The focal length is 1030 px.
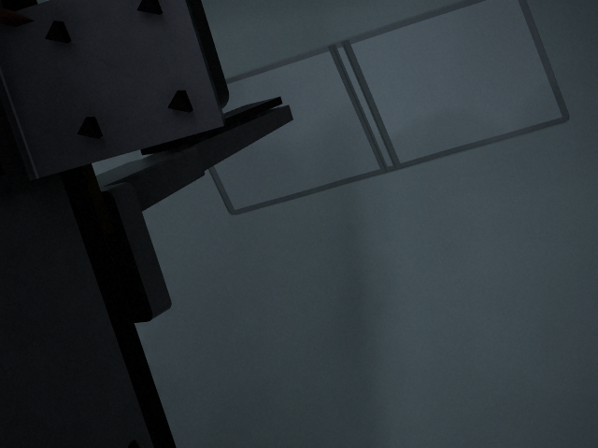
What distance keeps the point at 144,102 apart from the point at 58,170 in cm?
1.9

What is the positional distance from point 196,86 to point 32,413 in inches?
2.37

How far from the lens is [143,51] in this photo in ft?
0.542

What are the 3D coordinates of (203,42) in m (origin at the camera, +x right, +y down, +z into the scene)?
(-0.016, -0.031, 0.173)

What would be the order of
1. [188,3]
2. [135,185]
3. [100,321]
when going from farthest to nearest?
[135,185] > [100,321] > [188,3]

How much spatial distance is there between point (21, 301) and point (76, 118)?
0.032 m

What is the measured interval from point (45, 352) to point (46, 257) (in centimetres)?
1.6

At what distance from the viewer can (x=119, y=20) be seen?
0.540 ft

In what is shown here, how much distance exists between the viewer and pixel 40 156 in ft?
0.564

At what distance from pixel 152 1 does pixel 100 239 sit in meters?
0.047

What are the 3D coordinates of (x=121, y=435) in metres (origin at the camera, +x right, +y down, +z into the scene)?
(-0.032, 0.038, 0.185)

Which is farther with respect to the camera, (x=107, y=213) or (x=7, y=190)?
(x=107, y=213)

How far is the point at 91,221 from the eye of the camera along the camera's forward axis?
0.608 ft

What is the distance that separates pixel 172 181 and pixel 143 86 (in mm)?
56

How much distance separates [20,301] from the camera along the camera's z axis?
0.170 m

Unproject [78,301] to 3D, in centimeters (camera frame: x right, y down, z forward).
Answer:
(-3.9, 1.4, 18.1)

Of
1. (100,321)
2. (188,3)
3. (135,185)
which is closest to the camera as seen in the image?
(188,3)

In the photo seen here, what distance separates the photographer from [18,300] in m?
0.170

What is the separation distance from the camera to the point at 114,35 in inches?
6.51

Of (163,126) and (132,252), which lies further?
(132,252)

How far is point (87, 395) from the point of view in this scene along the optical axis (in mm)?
179

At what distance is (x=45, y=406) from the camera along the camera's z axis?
172mm
